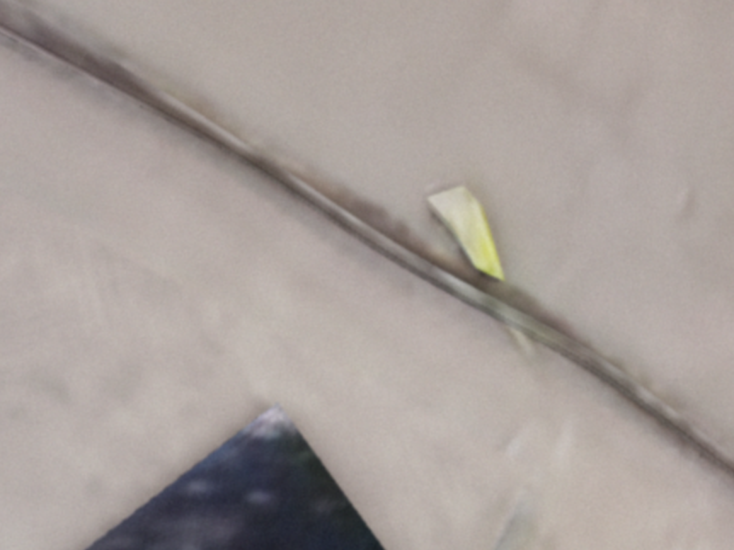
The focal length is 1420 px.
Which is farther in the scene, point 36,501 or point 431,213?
point 431,213

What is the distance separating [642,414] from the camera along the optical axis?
472mm

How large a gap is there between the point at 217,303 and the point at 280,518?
0.235 ft

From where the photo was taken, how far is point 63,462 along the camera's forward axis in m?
0.434

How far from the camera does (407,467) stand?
0.453 meters

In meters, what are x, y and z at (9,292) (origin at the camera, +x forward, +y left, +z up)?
(0.444, 0.112, -0.005)

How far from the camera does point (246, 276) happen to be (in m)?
0.459

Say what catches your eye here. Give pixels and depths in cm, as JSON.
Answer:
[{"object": "small yellow-green scrap", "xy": [470, 218], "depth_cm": 47.2}]

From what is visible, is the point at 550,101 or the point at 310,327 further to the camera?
the point at 550,101

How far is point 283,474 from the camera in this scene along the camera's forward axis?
439mm

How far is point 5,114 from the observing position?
0.458m

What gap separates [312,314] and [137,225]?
0.063 meters

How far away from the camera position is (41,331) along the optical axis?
0.443 meters

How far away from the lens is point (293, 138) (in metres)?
0.474

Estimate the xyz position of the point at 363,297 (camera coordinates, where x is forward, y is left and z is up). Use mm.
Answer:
(464, 1, -7)

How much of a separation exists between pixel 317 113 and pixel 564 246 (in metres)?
0.095

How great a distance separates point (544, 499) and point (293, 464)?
0.274ft

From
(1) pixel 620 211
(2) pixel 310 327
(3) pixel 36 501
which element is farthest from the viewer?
(1) pixel 620 211
